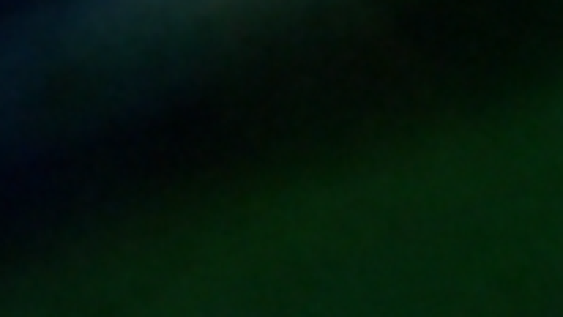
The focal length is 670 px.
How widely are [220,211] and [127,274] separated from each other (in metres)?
0.040

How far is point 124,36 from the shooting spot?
0.296m

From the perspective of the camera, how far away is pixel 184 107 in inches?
10.98

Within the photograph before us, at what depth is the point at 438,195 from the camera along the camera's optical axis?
24.1 cm

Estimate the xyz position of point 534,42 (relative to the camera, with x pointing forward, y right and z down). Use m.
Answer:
(0.251, 0.097, -0.046)

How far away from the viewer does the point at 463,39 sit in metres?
0.259

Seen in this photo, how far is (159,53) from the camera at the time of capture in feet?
0.950

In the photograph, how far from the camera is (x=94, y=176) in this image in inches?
10.98

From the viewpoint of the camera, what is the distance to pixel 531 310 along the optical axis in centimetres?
21.9

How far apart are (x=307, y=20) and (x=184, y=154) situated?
0.071 m

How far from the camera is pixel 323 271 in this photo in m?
0.243

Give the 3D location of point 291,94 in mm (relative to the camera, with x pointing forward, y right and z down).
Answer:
(270, 5, -24)

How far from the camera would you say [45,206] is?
0.918 ft

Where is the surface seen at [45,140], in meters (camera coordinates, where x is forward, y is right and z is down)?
(0.289, -0.086, -0.005)
